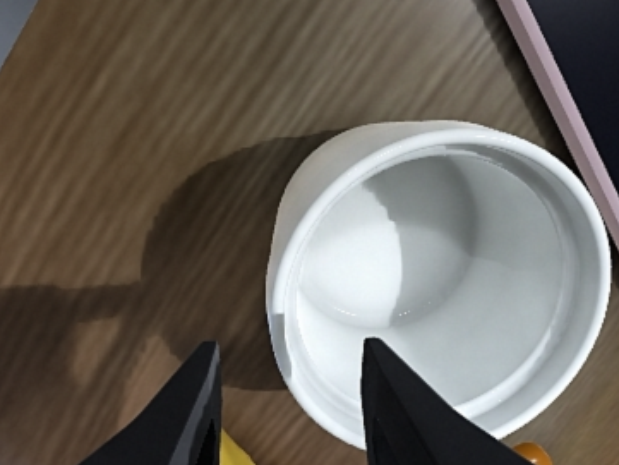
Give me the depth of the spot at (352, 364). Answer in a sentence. The photo places the spot at (352, 364) at a depth of 18.3 centimetres.
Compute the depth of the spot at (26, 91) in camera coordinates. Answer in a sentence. The estimated depth of the spot at (26, 91) from the camera is 17.5 centimetres.
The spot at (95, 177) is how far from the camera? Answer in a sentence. The camera sees the spot at (95, 177) at a depth of 18.6 centimetres.
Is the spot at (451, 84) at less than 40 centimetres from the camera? Yes.
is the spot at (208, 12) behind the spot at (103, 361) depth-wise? No.
